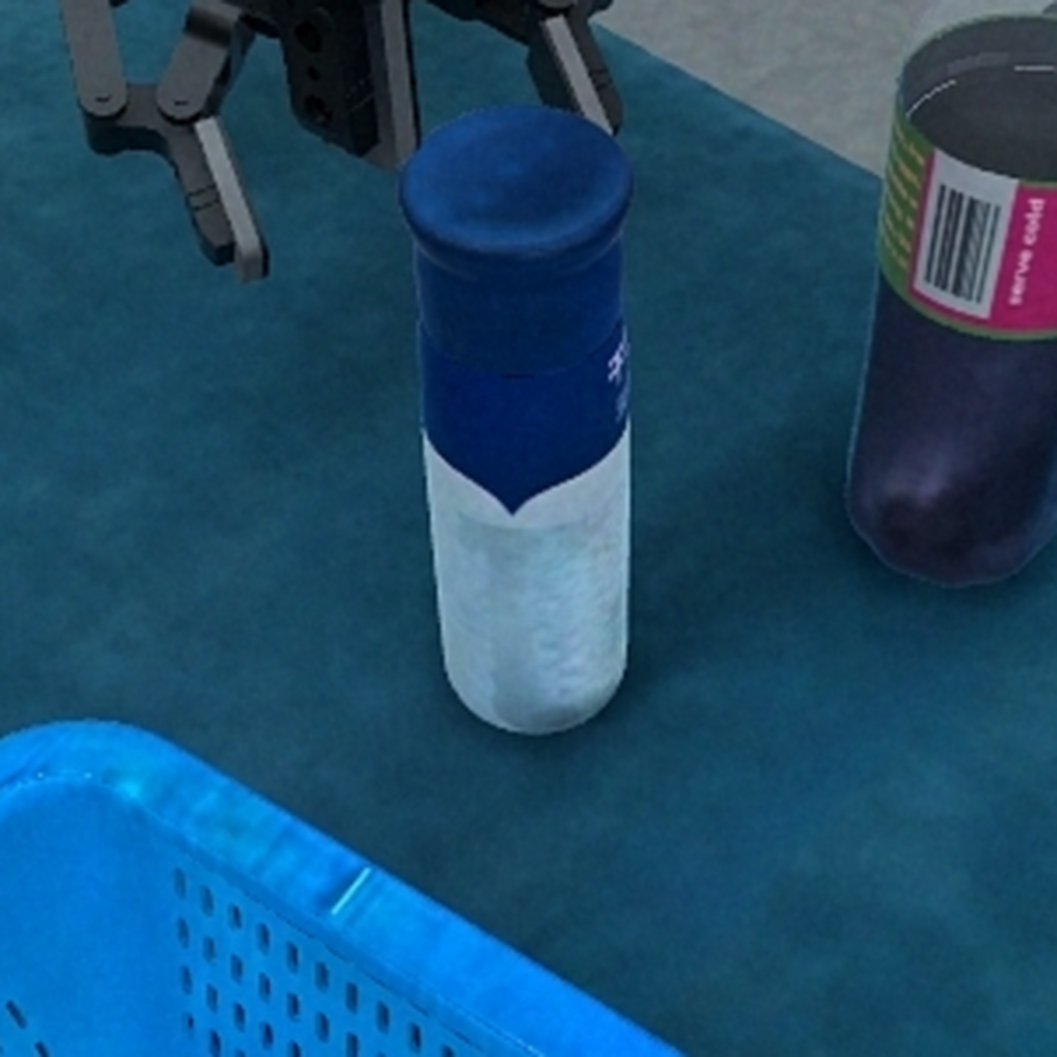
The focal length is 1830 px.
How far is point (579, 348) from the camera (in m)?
0.391
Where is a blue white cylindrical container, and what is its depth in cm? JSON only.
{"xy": [540, 523], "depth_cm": 42.6}
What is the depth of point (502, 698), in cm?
48.1
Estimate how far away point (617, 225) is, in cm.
37.2
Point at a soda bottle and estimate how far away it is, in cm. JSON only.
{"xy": [999, 379], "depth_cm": 44.3}
